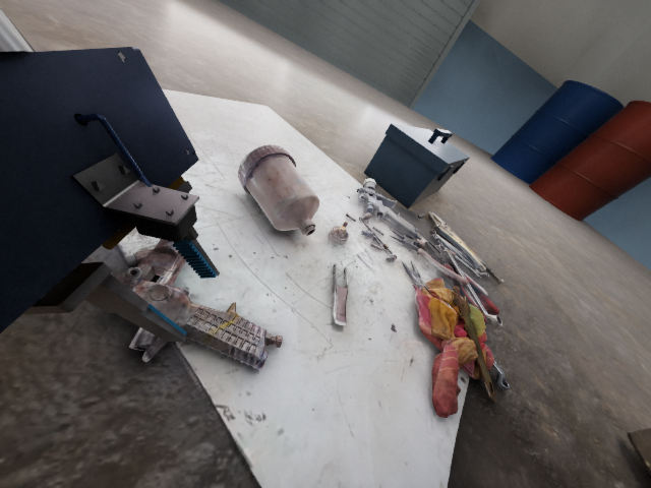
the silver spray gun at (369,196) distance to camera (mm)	532
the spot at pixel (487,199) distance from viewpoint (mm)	1160
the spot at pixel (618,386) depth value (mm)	474
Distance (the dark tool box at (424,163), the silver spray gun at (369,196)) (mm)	189
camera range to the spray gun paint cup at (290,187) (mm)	313
